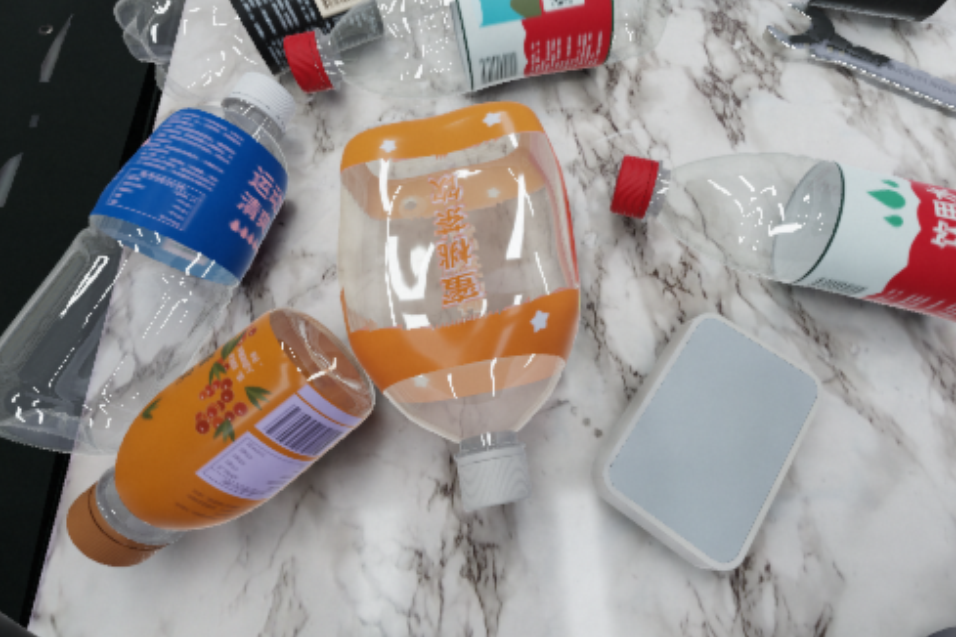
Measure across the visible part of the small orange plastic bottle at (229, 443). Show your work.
Physical size ≈ 6.1 cm
Edge pixels: (177, 379), (271, 496)
Size in pixels = sqrt((271 - 177)^2 + (496 - 379)^2) = 150 px
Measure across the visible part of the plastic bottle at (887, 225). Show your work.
Physical size ≈ 6.0 cm
Edge pixels: (871, 300), (899, 177)
Size in pixels = sqrt((899 - 871)^2 + (300 - 177)^2) = 126 px
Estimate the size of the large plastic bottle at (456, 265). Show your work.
Physical size ≈ 16.7 cm
Edge pixels: (434, 116), (487, 461)
Size in pixels = sqrt((487 - 434)^2 + (461 - 116)^2) = 349 px
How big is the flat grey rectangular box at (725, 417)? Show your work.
Physical size ≈ 10.8 cm
Edge pixels: (652, 535), (771, 345)
Size in pixels = sqrt((771 - 652)^2 + (535 - 345)^2) = 224 px
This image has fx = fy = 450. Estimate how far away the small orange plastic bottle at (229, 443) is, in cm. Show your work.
Distance = focal length * physical size / size in pixels = 450 * 6.1 / 150 = 18.3 cm
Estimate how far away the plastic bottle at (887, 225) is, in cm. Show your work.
Distance = focal length * physical size / size in pixels = 450 * 6.0 / 126 = 21.4 cm
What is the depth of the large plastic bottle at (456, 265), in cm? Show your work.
Distance = focal length * physical size / size in pixels = 450 * 16.7 / 349 = 21.5 cm
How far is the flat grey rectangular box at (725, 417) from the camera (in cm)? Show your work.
Distance = focal length * physical size / size in pixels = 450 * 10.8 / 224 = 21.7 cm
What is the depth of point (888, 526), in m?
0.219
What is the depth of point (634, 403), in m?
0.227
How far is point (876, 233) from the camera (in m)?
0.205
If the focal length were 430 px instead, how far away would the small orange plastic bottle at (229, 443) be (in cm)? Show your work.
Distance = focal length * physical size / size in pixels = 430 * 6.1 / 150 = 17.5 cm
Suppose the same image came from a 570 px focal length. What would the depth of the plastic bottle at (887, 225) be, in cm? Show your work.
Distance = focal length * physical size / size in pixels = 570 * 6.0 / 126 = 27.1 cm
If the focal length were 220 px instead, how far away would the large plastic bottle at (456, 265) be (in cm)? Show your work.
Distance = focal length * physical size / size in pixels = 220 * 16.7 / 349 = 10.5 cm
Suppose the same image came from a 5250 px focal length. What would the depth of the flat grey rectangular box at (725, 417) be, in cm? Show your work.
Distance = focal length * physical size / size in pixels = 5250 * 10.8 / 224 = 253.1 cm
